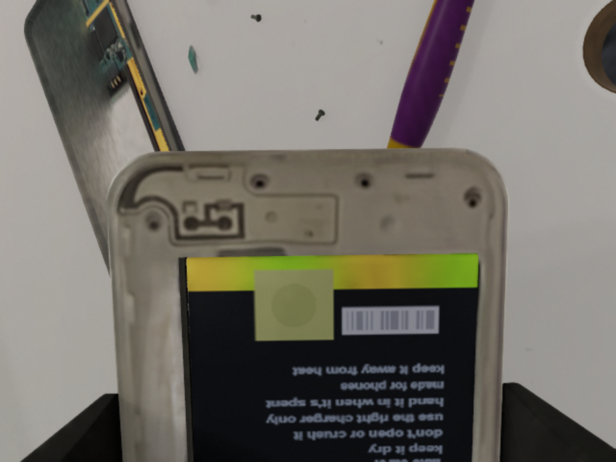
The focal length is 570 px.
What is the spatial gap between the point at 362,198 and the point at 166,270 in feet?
0.121

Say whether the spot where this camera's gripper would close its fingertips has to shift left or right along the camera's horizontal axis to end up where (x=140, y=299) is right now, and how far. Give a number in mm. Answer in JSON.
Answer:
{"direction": "left", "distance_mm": 31}

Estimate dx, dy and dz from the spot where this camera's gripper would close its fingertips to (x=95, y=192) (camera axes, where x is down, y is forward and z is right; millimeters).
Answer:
(-53, 164, -103)

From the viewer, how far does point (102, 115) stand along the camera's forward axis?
26.0cm

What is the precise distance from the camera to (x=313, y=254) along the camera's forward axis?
0.100m

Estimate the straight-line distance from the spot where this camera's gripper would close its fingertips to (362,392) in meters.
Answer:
0.012

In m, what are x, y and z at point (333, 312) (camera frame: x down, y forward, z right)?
(0.015, 0.102, 0.005)

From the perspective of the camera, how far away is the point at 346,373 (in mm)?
103

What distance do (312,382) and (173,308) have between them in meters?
0.028

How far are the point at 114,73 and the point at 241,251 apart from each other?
7.11 inches

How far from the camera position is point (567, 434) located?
0.086 metres

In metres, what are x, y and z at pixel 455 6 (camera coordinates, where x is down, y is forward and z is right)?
(-0.056, 0.143, 0.037)

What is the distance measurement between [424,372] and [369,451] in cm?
1.8

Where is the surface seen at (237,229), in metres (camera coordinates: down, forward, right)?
(0.000, 0.100, -0.012)

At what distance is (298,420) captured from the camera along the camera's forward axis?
0.105m

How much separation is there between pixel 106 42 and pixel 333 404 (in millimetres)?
206

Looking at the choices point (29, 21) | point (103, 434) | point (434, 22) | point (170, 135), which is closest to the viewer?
point (103, 434)

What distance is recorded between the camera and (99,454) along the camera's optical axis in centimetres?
9.5

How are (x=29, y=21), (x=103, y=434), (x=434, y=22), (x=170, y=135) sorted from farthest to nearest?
1. (x=29, y=21)
2. (x=170, y=135)
3. (x=434, y=22)
4. (x=103, y=434)

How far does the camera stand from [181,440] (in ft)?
0.345

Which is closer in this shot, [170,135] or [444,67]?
[444,67]

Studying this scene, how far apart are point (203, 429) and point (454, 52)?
4.33 inches

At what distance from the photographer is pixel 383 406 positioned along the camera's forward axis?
0.104m

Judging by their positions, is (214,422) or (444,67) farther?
(444,67)

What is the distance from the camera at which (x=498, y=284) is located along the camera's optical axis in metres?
0.102

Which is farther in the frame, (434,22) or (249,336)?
(434,22)
